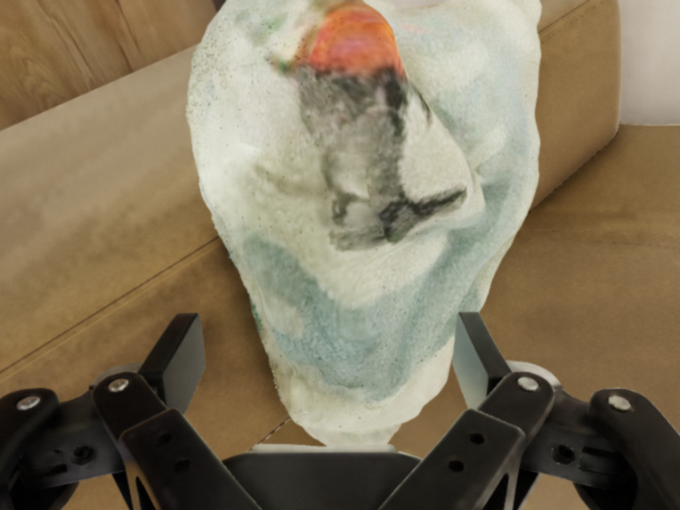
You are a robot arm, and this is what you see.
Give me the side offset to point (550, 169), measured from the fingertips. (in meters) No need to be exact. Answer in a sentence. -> Compared with the fingertips, point (550, 169) sits off to the side by 0.13 meters right.
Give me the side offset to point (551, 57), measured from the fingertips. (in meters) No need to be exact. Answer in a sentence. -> Compared with the fingertips, point (551, 57) sits off to the side by 0.12 meters right.
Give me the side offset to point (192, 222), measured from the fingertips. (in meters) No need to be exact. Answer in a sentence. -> Compared with the fingertips, point (192, 222) sits off to the side by 0.06 meters left.
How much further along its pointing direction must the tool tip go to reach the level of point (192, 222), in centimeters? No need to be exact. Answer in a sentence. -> Projected onto the approach axis, the distance from the fingertips to point (192, 222) comes to 3 centimeters.
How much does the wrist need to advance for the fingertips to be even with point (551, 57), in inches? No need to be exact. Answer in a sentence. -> Along the gripper's pointing direction, point (551, 57) lies ahead of the fingertips by 5 inches.
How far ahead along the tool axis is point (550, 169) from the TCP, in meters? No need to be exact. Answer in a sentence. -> Measured along the approach axis, the fingertips are short of point (550, 169) by 0.13 meters.
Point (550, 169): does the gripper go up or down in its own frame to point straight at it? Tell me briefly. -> The gripper should go up.
